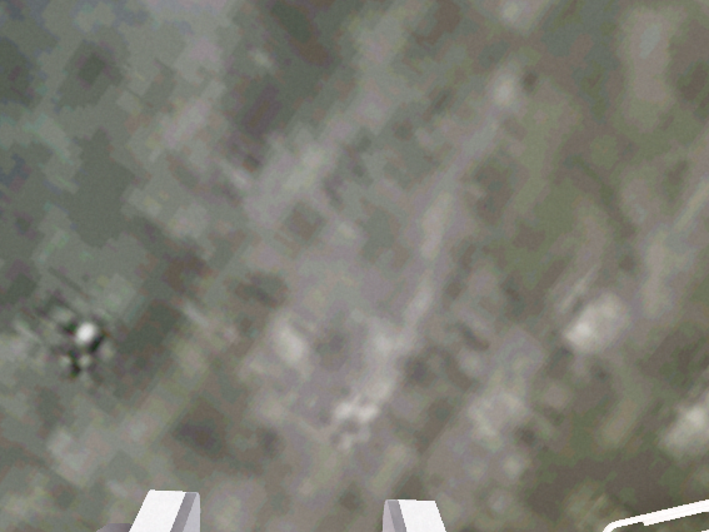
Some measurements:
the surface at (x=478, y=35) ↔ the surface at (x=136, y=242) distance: 7 cm.
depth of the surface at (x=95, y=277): 19 cm.
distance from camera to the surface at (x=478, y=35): 19 cm.
